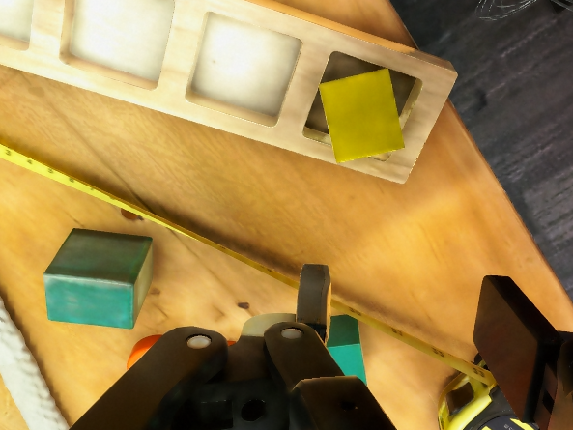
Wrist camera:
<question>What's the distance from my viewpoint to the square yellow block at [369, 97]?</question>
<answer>Somewhere near 231 millimeters.</answer>
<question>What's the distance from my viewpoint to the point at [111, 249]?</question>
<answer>Somewhere near 280 millimeters.</answer>
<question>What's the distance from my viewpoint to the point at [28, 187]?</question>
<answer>Somewhere near 280 millimeters.</answer>
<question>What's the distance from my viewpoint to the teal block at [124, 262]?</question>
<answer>Somewhere near 273 millimeters.</answer>
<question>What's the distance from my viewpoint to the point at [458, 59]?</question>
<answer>Somewhere near 1107 millimeters.</answer>
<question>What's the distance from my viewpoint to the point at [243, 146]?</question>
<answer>Somewhere near 266 millimeters.</answer>
